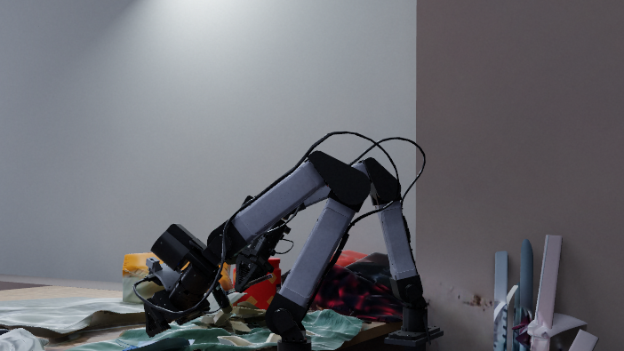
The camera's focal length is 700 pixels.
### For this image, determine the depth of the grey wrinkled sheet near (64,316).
2.04 m

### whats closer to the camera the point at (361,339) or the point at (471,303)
the point at (361,339)

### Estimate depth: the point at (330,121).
2.88 m

